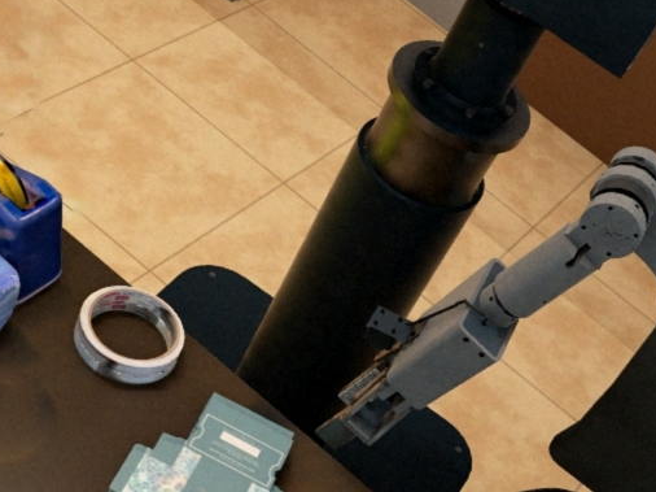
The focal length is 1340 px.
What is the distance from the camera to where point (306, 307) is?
1.577 m

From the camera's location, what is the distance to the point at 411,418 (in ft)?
6.570

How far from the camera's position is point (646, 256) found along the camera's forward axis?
3.239 ft

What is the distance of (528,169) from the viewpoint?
3037 mm

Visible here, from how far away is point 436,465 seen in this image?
195.6cm

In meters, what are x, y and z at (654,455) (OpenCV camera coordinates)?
(0.421, 0.270, 1.702)

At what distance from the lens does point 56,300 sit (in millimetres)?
1236

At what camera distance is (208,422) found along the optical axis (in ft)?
3.813

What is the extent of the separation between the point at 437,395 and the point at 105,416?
304mm

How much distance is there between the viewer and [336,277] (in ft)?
5.014

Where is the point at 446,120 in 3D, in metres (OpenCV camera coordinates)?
(0.122, -0.129, 1.371)

